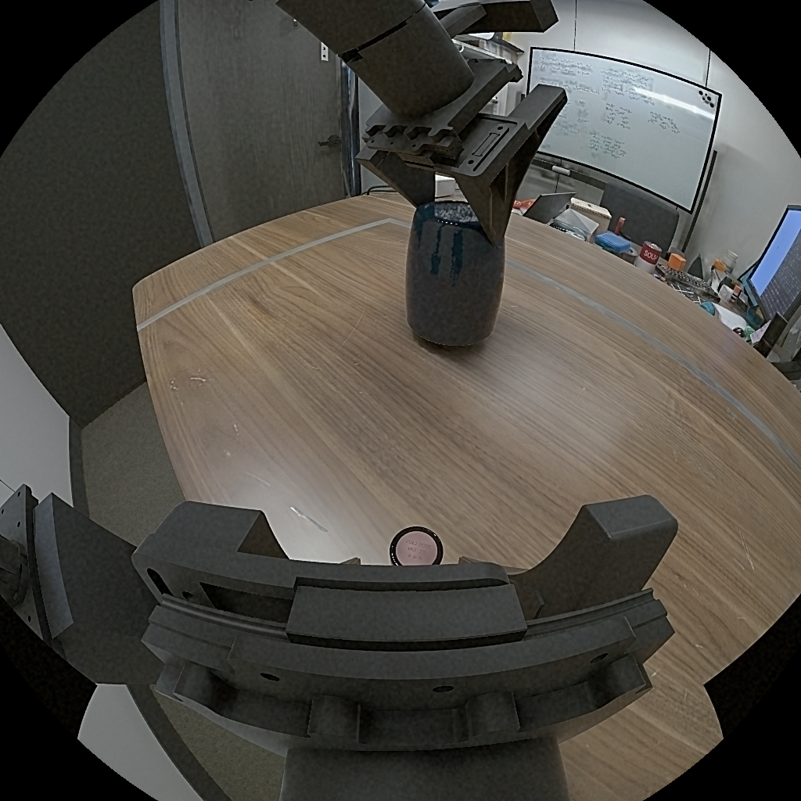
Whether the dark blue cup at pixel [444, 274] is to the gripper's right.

yes

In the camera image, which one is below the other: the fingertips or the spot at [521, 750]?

the spot at [521, 750]

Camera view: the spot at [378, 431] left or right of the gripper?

left

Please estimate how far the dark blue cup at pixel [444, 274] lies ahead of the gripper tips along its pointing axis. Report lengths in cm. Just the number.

12.9

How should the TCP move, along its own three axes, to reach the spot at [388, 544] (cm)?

left 1.2, then down 1.1, then forward 2.5

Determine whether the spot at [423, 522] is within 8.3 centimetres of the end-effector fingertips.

yes

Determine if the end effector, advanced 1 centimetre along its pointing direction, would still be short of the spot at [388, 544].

yes

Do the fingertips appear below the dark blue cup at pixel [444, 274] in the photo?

yes

